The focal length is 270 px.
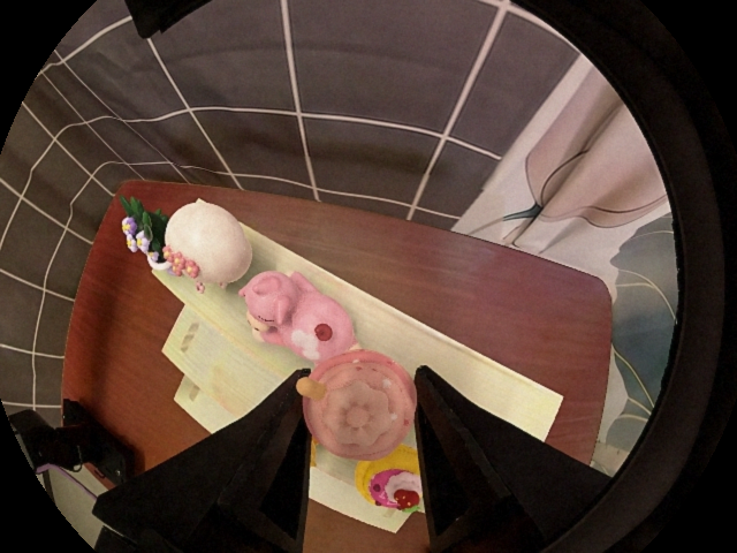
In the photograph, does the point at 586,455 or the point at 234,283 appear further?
the point at 586,455

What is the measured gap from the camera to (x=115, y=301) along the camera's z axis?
0.305 metres

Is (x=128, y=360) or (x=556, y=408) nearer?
(x=556, y=408)

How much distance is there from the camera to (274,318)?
4.56 inches

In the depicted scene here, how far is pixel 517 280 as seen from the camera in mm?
331

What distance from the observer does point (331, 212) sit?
0.351m

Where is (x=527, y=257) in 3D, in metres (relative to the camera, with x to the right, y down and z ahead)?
(0.232, -0.028, 0.341)

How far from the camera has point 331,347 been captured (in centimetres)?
12.0

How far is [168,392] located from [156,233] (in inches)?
11.60

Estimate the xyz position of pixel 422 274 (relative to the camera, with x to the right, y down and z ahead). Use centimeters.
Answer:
(6.7, -0.2, 33.0)

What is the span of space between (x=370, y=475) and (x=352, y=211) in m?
0.304

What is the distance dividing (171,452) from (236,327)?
318mm

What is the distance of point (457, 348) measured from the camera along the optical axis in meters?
0.140

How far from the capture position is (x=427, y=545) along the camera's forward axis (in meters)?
0.223

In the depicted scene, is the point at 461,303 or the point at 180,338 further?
the point at 461,303

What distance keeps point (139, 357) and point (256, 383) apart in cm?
27.3

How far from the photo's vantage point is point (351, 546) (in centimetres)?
22.3
